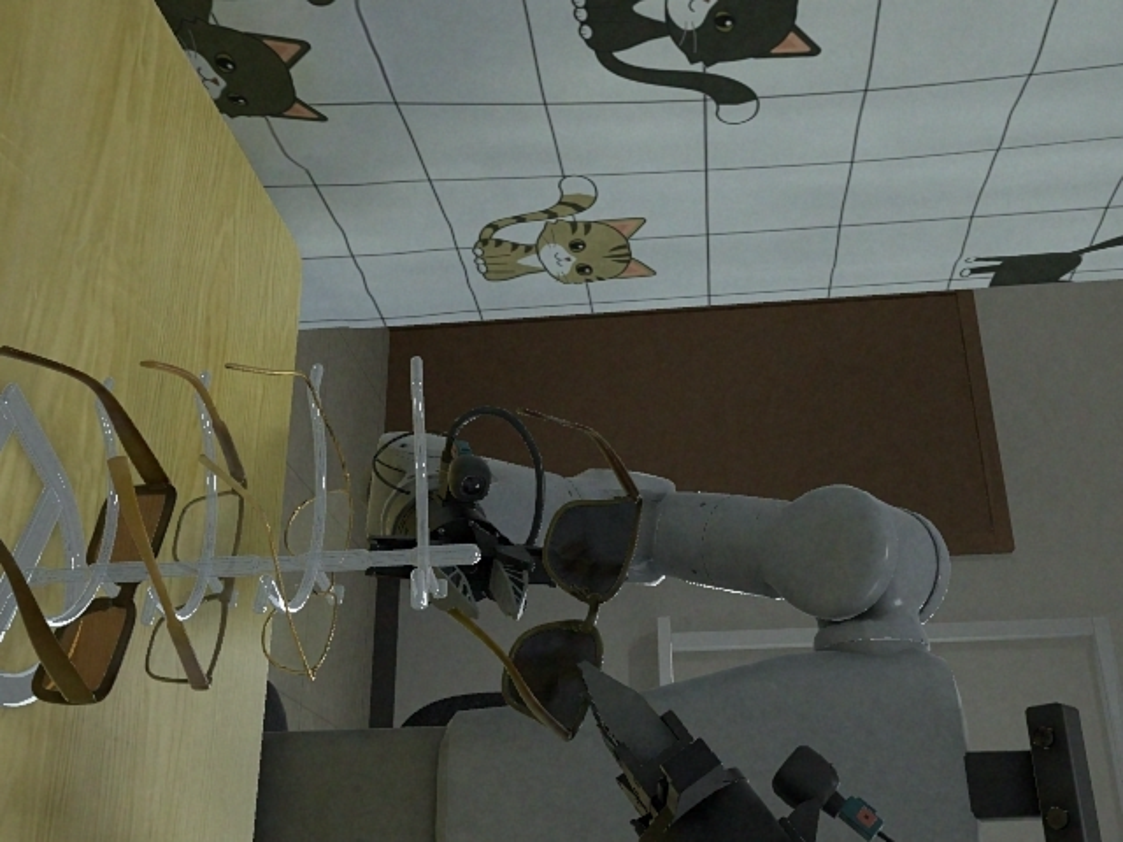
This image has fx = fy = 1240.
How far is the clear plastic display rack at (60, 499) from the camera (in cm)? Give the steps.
True span ≈ 12.4 cm
Edge pixels: (10, 382), (93, 597)
Span in pixels = sqrt((93 - 10)^2 + (597 - 382)^2) = 230 px
Depth = focal length * true span / span in pixels = 1240 * 12.4 / 230 = 66.9 cm
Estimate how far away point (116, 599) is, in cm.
66.6
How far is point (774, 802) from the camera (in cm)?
95.3
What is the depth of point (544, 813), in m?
0.976
